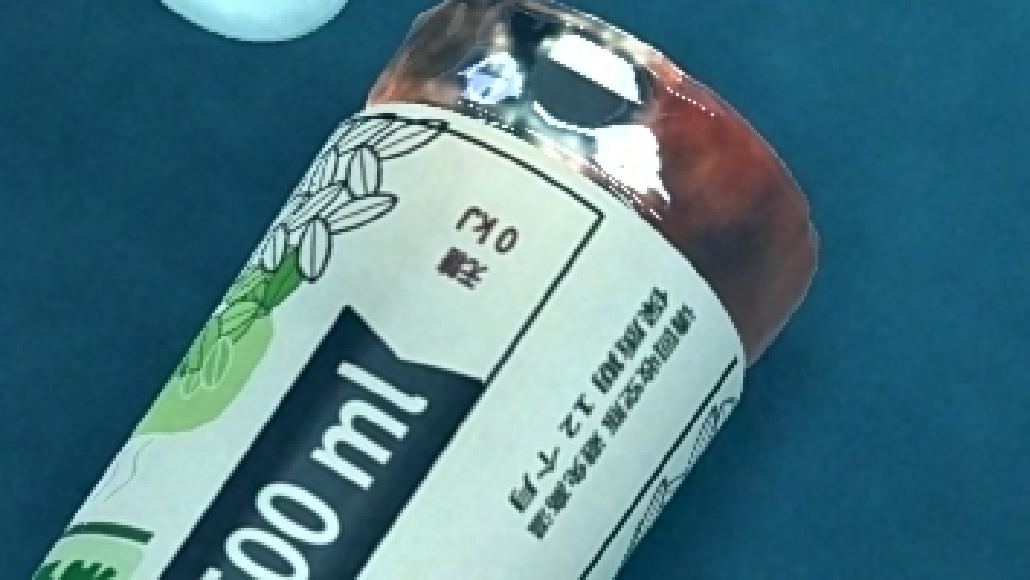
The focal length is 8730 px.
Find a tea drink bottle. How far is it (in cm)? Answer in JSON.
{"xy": [398, 297], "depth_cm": 118.0}
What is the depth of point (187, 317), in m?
1.257
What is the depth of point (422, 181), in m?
1.190
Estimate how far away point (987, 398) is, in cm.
124.0
